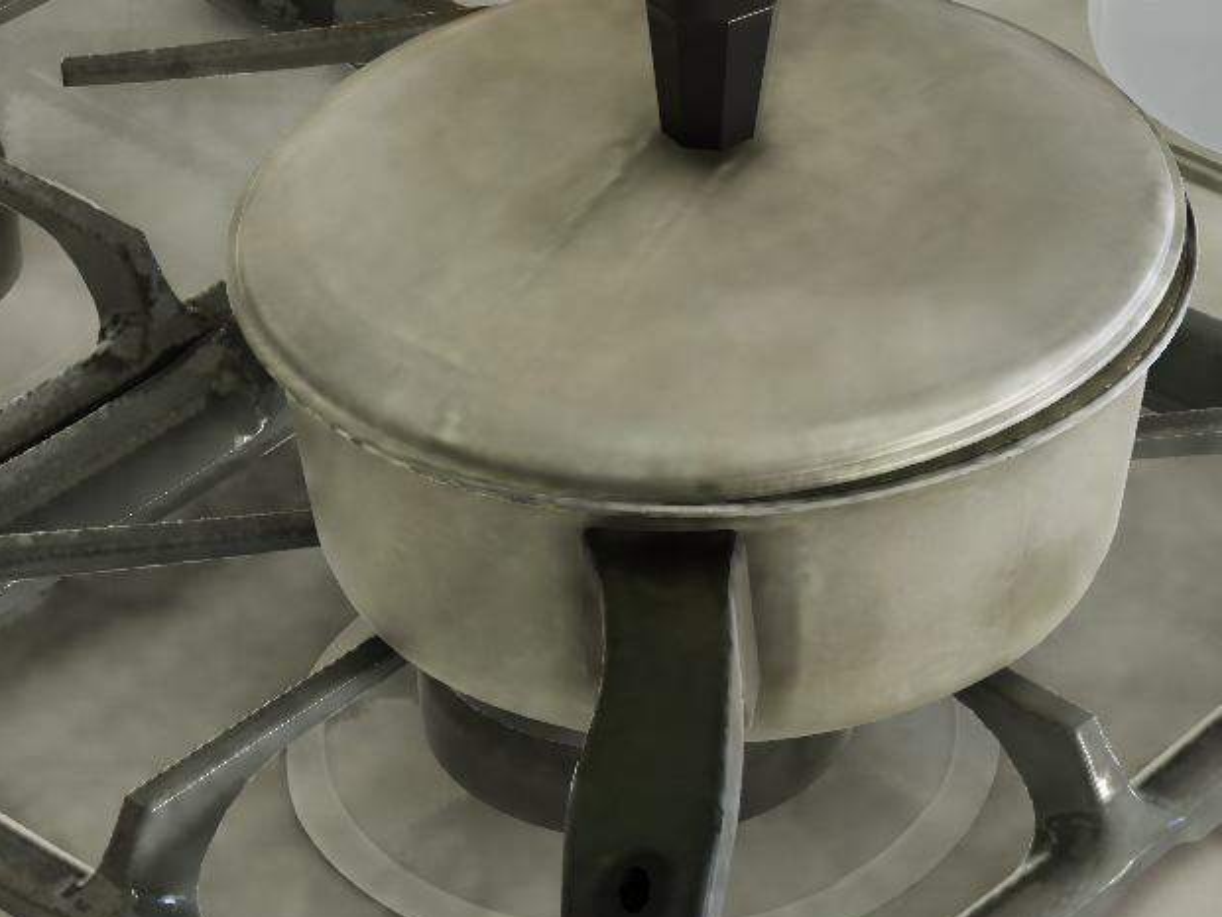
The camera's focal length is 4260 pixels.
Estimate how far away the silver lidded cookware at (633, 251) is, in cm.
70.0
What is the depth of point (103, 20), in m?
0.997
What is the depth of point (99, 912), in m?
0.709
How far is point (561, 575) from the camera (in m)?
0.677
